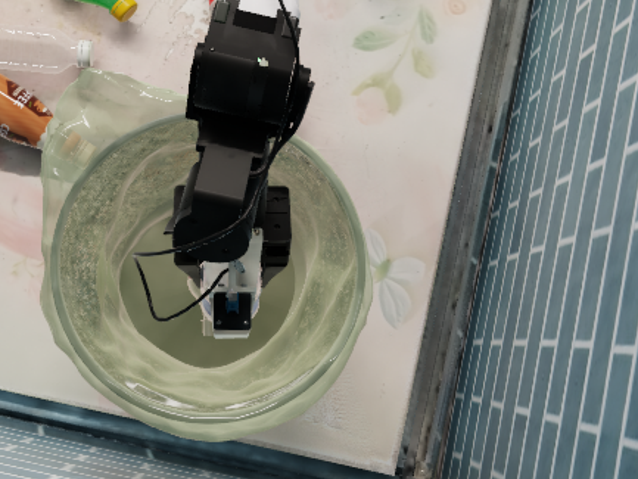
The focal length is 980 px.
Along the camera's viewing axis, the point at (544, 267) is 91 cm out.
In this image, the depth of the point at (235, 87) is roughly 70 cm.
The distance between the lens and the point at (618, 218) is 75 cm.
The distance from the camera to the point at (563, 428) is 78 cm.
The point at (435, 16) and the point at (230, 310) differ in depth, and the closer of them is the point at (230, 310).
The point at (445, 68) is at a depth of 115 cm.
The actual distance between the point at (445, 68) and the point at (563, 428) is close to 51 cm.
